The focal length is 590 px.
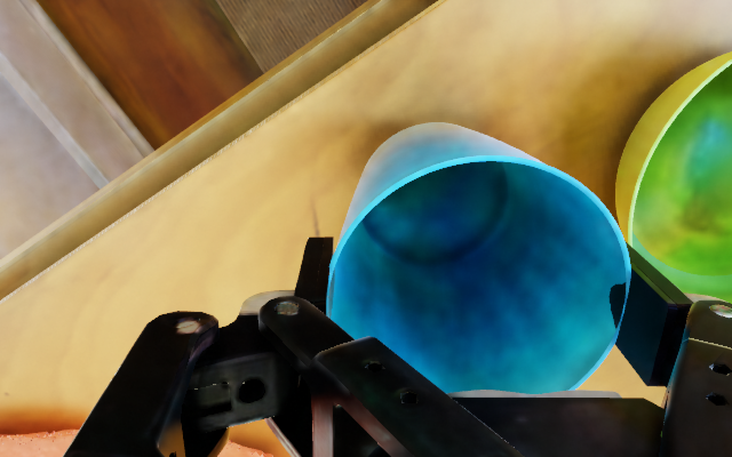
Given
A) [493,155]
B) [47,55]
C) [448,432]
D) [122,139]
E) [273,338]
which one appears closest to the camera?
[448,432]

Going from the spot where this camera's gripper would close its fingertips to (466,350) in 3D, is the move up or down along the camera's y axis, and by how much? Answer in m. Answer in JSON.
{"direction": "down", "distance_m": 0.030}

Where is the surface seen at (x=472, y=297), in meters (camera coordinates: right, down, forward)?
(0.038, 0.024, 0.209)

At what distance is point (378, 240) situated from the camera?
0.746ft

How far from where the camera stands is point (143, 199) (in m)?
0.283

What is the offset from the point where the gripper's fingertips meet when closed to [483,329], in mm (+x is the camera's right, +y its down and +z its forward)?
(12, 25, 22)

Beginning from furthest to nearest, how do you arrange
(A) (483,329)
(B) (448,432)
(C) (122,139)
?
(C) (122,139) → (A) (483,329) → (B) (448,432)

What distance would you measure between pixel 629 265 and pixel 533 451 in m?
0.073

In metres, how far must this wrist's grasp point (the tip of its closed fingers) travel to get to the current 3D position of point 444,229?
0.057

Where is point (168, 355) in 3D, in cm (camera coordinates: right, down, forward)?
(-3.4, 2.2, 10.1)

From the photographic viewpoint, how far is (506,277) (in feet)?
0.677

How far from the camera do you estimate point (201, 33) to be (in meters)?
0.939

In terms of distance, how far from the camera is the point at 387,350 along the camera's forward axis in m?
0.097

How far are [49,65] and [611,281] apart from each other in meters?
0.936

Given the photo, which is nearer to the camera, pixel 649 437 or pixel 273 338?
pixel 649 437

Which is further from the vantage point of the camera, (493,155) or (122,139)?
(122,139)

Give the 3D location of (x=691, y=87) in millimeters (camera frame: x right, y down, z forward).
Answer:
(101, -44, 184)

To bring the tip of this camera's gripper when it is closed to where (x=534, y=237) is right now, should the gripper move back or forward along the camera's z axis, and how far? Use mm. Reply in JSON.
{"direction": "forward", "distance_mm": 27}

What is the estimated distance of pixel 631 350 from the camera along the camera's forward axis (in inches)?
5.61

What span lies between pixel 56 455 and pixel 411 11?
25.0cm

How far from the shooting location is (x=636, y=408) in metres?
0.095

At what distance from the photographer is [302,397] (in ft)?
0.392

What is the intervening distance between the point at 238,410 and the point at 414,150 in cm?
8.0

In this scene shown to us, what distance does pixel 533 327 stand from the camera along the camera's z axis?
182 millimetres

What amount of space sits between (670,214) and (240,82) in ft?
2.739

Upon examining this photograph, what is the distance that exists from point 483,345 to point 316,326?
0.092m

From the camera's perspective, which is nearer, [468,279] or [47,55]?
[468,279]
